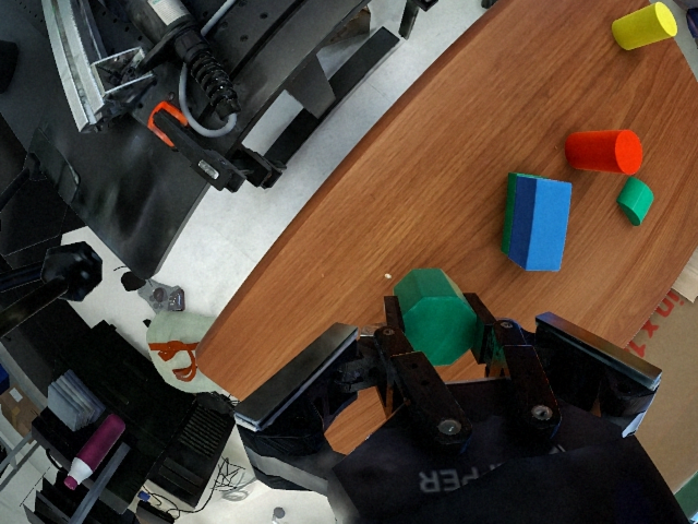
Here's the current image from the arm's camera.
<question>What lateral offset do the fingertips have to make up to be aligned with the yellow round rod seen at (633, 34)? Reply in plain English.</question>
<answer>In the left-right direction, the yellow round rod seen at (633, 34) is displaced from the claw by 19.1 cm right.</answer>
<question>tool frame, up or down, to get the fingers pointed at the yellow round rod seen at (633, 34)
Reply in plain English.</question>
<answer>For pointing at the yellow round rod seen at (633, 34), the required vertical shift in the gripper frame is up.</answer>
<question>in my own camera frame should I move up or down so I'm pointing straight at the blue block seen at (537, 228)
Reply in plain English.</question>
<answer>To be aimed dead at the blue block seen at (537, 228), I should move in my camera view up.</answer>
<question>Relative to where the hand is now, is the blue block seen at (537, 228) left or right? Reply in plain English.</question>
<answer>To grasp the blue block seen at (537, 228), the jaws have to slide right.</answer>
